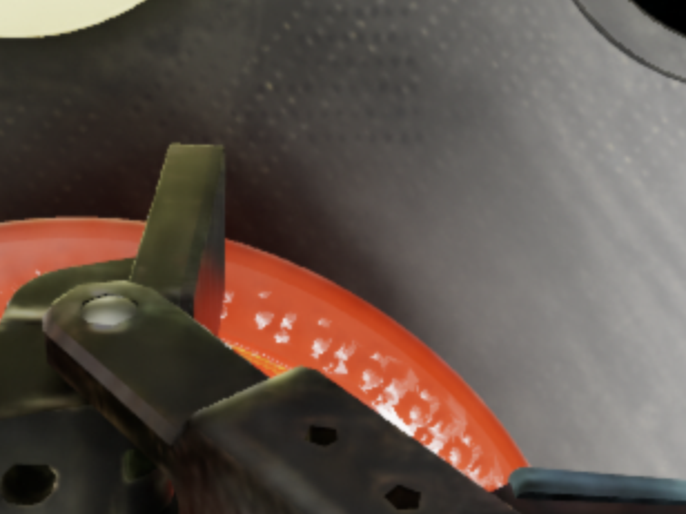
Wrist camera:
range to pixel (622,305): 10.4 inches
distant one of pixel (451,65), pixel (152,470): pixel (451,65)
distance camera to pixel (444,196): 10.2 inches
